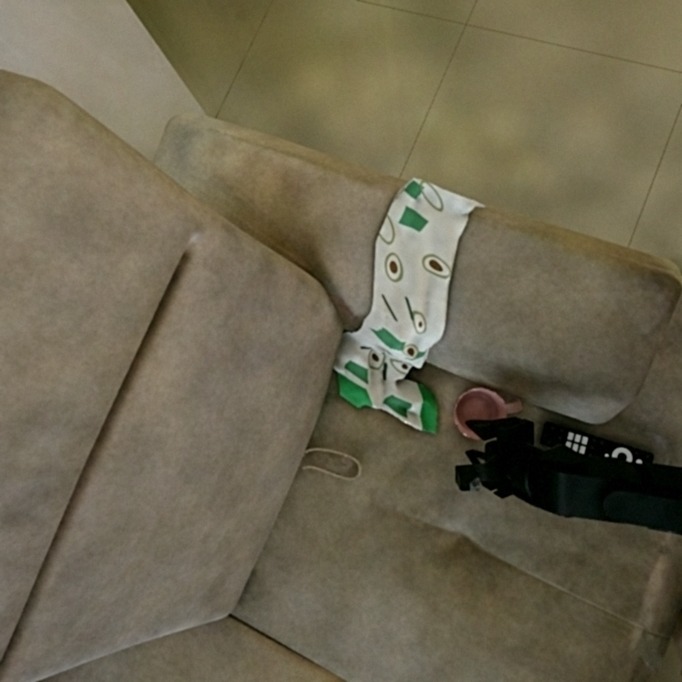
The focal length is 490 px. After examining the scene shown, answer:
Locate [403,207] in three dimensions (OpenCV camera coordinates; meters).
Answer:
(0.095, -0.202, 0.733)

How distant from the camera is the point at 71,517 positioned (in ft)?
1.677

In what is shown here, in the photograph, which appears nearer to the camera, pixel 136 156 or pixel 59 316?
pixel 59 316

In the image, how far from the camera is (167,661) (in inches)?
33.34

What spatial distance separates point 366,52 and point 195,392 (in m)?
1.246

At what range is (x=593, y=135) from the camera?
1.252 meters

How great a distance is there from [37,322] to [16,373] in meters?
0.047

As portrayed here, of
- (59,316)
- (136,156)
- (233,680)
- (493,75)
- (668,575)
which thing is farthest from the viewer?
(493,75)

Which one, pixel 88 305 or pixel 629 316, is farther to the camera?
pixel 629 316

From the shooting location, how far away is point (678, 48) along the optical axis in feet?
4.112

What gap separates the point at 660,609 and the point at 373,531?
1.445 feet

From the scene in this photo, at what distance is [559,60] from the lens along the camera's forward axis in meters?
1.304

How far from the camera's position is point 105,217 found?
17.57 inches

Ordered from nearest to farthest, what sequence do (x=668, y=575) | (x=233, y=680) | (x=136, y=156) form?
(x=136, y=156) → (x=668, y=575) → (x=233, y=680)

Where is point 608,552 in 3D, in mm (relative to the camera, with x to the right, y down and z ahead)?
(413, 326, 747)

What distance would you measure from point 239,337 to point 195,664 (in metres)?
0.613

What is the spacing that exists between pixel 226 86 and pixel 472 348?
121.5 cm

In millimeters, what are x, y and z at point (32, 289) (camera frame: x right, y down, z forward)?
(-261, -44, 410)

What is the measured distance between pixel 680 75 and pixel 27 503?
5.352 ft

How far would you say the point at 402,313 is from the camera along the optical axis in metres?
0.729

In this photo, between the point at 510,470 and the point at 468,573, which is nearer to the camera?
the point at 510,470

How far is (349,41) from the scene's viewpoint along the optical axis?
1430 mm

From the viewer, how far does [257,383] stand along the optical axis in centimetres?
67.1
